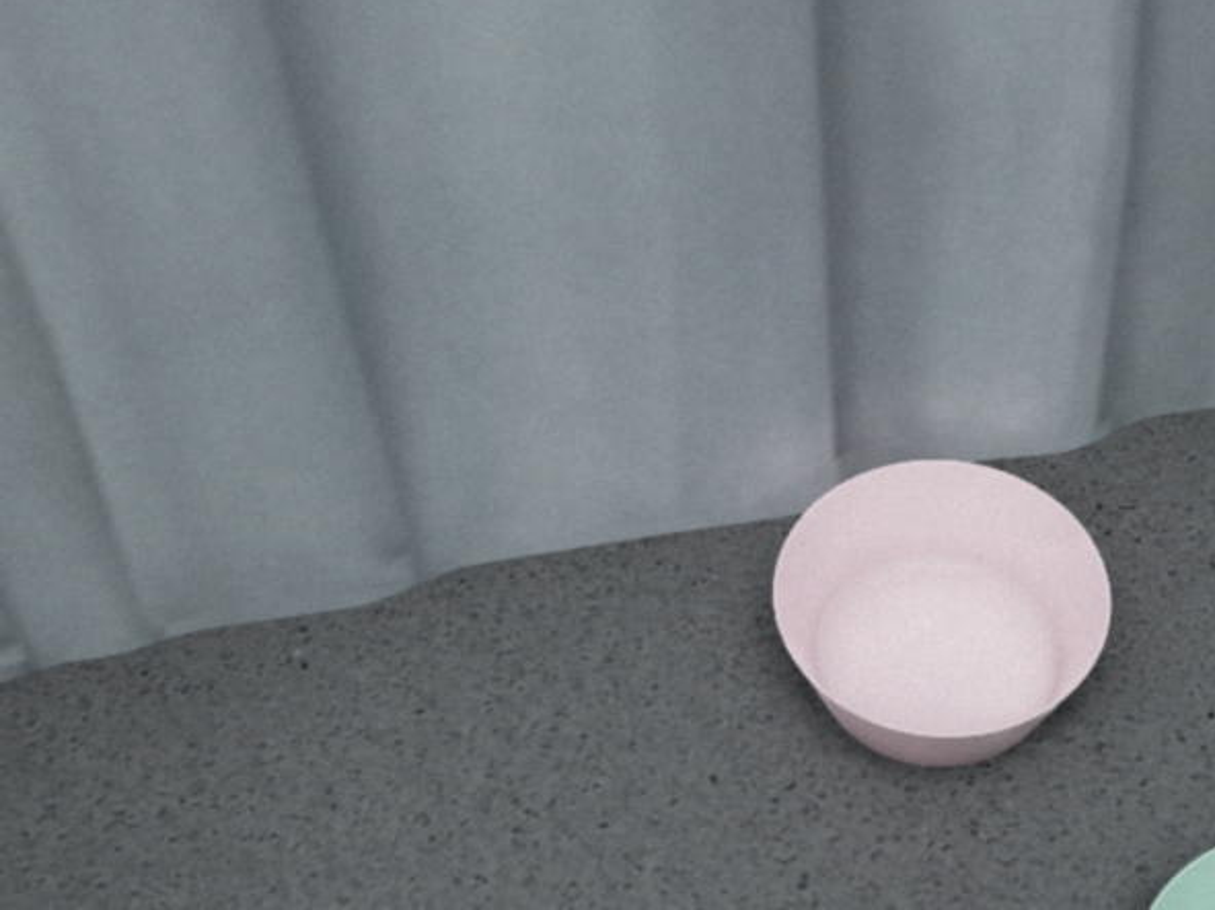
Prompt: How far should the jaws open to grab the pink bowl near column 936, row 646? I need it in cm. Return JSON.
Response: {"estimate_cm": 11.0}

Prompt: How far away from the viewer does the pink bowl near column 936, row 646 sit? I need it in cm. Return JSON.
Response: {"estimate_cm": 67.8}

